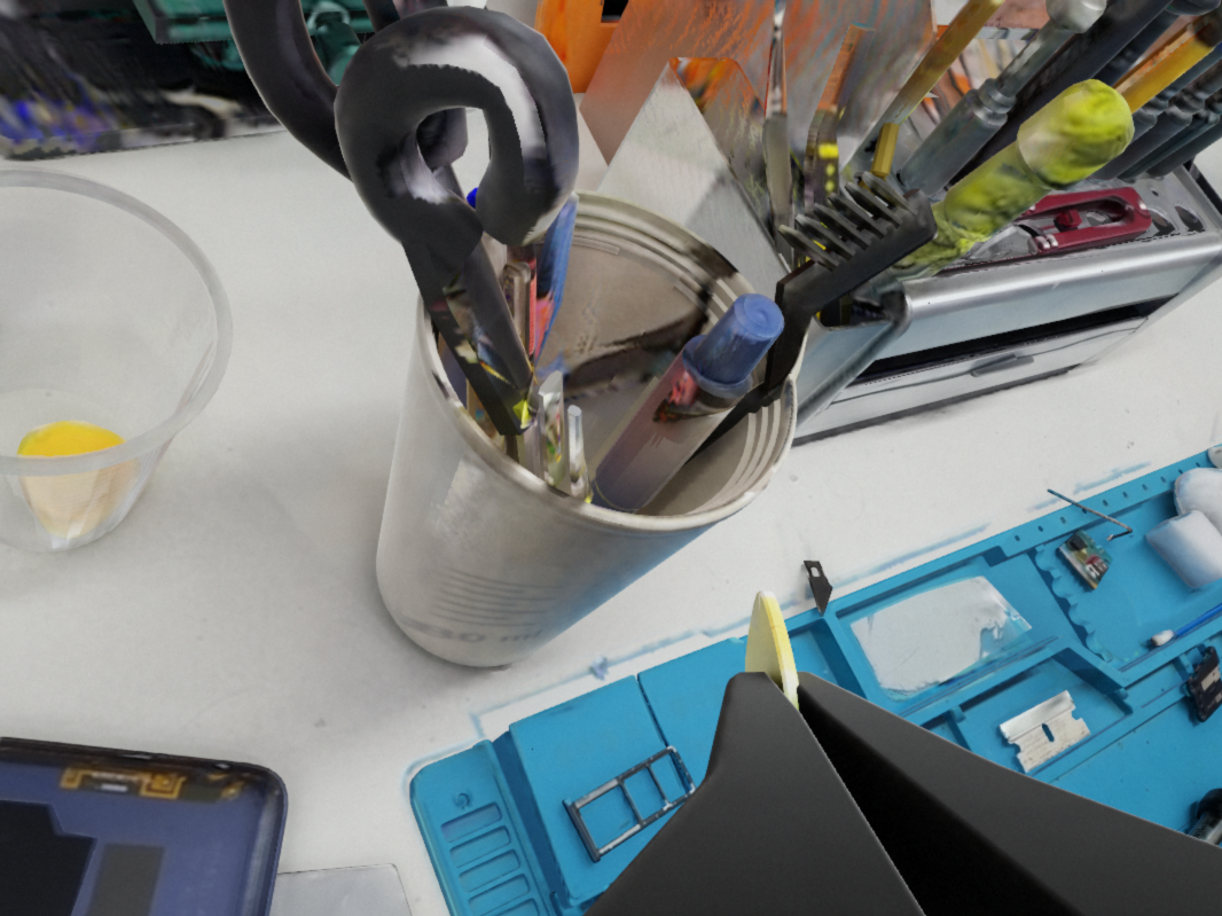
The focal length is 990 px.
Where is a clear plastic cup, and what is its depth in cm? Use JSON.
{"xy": [136, 349], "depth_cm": 25.3}
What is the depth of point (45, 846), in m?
0.224
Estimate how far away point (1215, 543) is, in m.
0.413
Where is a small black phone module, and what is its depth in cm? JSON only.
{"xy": [1204, 705], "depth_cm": 38.5}
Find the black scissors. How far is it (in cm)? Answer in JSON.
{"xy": [451, 70], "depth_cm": 13.9}
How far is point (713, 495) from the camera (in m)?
0.215
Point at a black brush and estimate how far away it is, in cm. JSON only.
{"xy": [876, 237], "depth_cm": 21.9}
